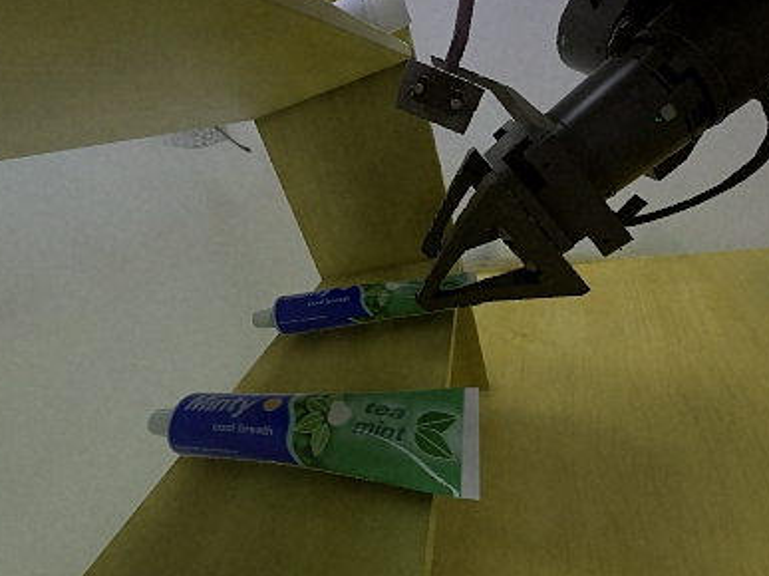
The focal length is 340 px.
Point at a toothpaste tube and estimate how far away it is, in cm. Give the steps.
Position in the image: (328, 304)
Opposite edges: (346, 286), (353, 325)
Span in pixels = sqrt((353 - 346)^2 + (325 - 286)^2) = 40 px
Actual span: about 2.9 cm
Distance = focal length * actual span / span in pixels = 340 * 2.9 / 40 = 24.6 cm
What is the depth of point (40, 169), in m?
0.218
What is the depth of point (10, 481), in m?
0.188
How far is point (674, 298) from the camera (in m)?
0.431
